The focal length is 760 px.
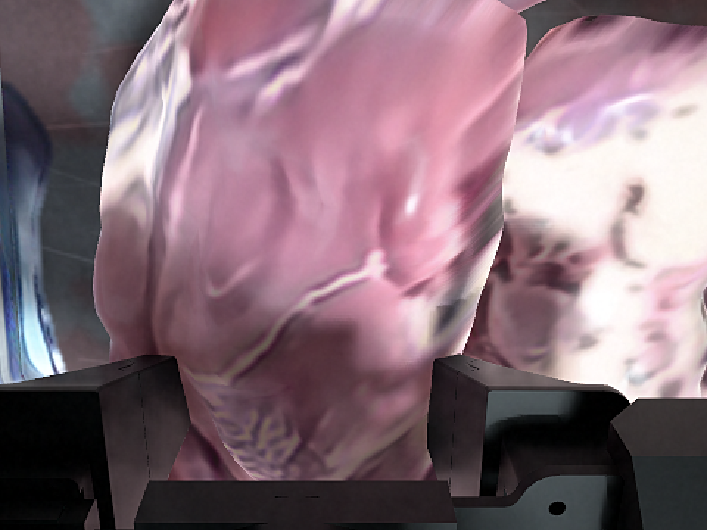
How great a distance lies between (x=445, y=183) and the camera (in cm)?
16.0

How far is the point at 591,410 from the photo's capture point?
0.148 m

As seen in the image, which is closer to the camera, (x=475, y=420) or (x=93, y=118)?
(x=475, y=420)

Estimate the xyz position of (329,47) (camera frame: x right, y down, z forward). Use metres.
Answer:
(-0.005, -0.046, 0.161)

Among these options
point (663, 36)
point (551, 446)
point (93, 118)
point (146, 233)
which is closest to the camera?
point (551, 446)

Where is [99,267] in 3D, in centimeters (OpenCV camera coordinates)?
(-6.6, 0.1, 19.5)

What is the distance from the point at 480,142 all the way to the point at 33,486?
4.46 inches

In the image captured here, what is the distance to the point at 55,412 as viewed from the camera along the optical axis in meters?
0.146

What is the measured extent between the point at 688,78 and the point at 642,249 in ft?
0.176

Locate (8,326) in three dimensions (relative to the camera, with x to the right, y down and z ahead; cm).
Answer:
(-15.7, 2.8, 34.2)

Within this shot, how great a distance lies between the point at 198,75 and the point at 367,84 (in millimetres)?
44

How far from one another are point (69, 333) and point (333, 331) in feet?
0.693

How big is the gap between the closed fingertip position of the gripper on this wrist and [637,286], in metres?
0.106

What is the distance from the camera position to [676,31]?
21.9 cm

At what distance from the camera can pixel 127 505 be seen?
16.2cm

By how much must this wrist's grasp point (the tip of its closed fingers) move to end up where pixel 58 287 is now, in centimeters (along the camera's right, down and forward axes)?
(-12.0, -1.6, 11.6)

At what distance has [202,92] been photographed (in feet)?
0.574

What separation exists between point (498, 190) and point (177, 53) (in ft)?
0.276

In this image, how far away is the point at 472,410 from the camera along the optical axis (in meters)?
0.157

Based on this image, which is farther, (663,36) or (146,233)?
(663,36)

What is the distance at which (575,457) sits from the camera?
0.466 ft

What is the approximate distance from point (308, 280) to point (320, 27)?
0.180 ft

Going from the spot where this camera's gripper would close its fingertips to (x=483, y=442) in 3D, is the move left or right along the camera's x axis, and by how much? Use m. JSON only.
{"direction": "right", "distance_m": 0.037}

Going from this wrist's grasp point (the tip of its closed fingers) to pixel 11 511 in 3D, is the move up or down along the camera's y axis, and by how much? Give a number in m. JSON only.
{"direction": "down", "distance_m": 0.020}

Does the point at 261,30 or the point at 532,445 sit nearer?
the point at 532,445

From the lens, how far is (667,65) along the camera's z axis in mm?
214

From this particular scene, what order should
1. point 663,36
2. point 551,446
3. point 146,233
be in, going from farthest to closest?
point 663,36
point 146,233
point 551,446
